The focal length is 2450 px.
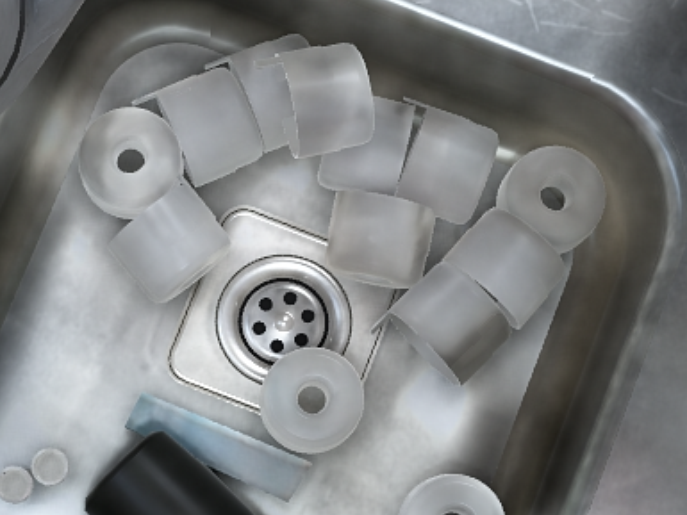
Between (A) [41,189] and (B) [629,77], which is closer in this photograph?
(B) [629,77]

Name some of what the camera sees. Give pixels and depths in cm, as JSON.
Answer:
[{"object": "pale blue strip", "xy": [179, 423], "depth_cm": 126.1}]

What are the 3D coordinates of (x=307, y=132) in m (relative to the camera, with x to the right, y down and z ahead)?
(-0.017, -0.061, 1.196)

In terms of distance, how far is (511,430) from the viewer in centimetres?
127.4

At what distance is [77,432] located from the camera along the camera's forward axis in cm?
126.2

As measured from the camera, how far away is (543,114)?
4.110 ft

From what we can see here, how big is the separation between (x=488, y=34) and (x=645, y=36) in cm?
7.6

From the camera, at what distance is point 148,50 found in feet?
4.229

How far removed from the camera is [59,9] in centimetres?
70.0

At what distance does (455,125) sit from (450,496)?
0.187 m

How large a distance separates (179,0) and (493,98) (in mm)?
173

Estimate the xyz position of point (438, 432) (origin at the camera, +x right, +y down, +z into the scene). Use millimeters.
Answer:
(49, 91, 1272)

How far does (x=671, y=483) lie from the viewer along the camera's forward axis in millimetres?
1164

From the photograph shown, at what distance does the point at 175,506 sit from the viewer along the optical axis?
1200 mm

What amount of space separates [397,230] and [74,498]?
21.6cm

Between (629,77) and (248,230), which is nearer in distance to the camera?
(629,77)

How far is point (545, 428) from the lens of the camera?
49.95 inches
